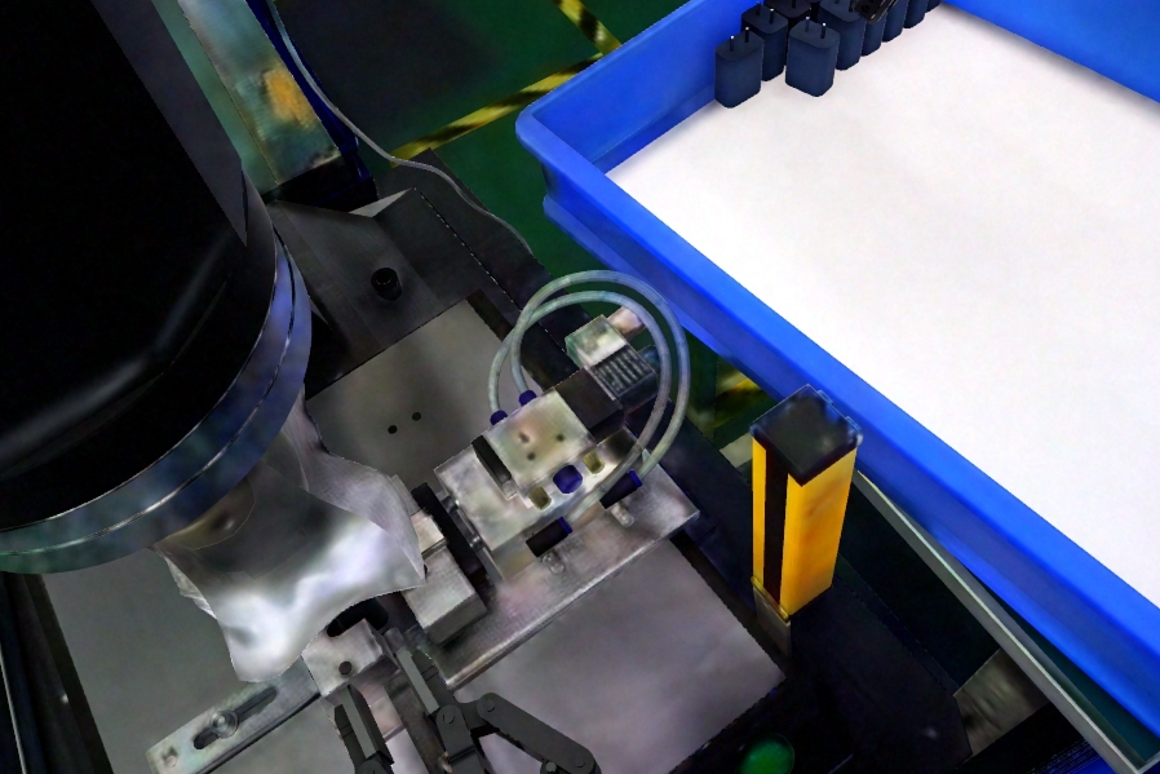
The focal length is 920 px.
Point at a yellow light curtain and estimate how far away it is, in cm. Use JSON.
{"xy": [802, 514], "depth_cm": 38.7}
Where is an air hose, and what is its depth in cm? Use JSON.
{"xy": [623, 469], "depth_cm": 52.5}
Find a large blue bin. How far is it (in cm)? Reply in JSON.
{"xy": [1021, 574], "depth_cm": 50.0}
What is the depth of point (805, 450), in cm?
36.0
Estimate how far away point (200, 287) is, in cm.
24.3
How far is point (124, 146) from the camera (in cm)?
20.7
